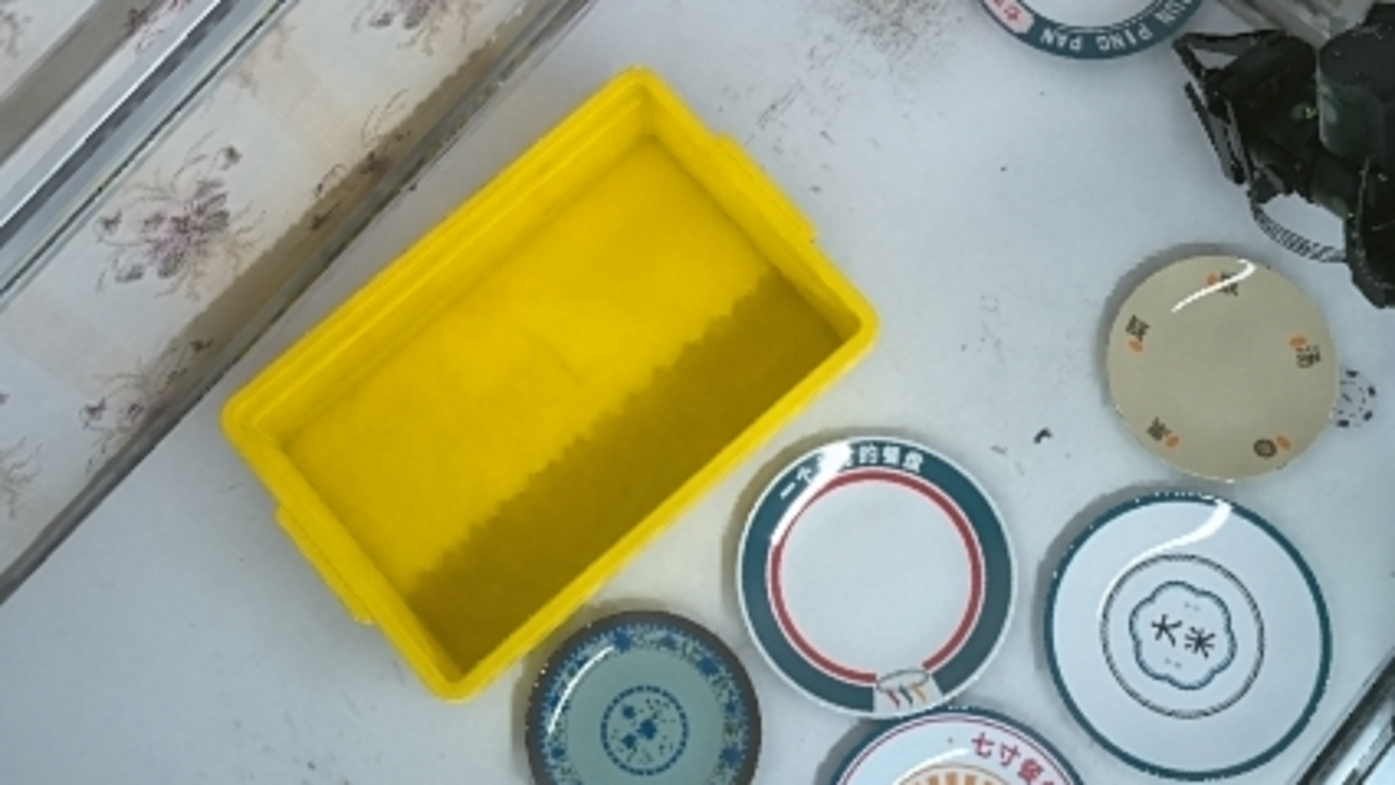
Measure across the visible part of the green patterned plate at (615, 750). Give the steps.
True size ≈ 15.3 cm
Edge pixels: (525, 730), (760, 730)
Apparent size = 760 − 525 = 235 px
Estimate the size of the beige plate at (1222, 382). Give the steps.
True size ≈ 15.2 cm
Edge pixels: (1106, 369), (1338, 369)
Apparent size = 1338 − 1106 = 232 px
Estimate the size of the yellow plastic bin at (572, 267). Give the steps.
True size ≈ 37.8 cm
Edge pixels: (322, 575), (770, 182)
Apparent size = √((770 − 322)² + (575 − 182)²) = 596 px
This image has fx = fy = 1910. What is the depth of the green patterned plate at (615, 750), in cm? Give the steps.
Depth = focal length × true size ÷ apparent size = 1910 × 15.3 ÷ 235 = 124.4 cm
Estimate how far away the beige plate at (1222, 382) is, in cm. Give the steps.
Depth = focal length × true size ÷ apparent size = 1910 × 15.2 ÷ 232 = 125.1 cm
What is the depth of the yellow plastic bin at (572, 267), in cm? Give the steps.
Depth = focal length × true size ÷ apparent size = 1910 × 37.8 ÷ 596 = 121.1 cm
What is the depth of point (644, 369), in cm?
131.1
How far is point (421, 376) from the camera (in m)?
1.318
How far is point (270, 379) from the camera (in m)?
1.224
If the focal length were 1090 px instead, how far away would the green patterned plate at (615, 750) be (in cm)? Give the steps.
Depth = focal length × true size ÷ apparent size = 1090 × 15.3 ÷ 235 = 71.0 cm
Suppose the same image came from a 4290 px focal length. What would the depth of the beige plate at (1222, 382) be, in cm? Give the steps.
Depth = focal length × true size ÷ apparent size = 4290 × 15.2 ÷ 232 = 281.1 cm
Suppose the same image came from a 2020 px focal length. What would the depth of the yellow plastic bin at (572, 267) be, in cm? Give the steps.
Depth = focal length × true size ÷ apparent size = 2020 × 37.8 ÷ 596 = 128.1 cm
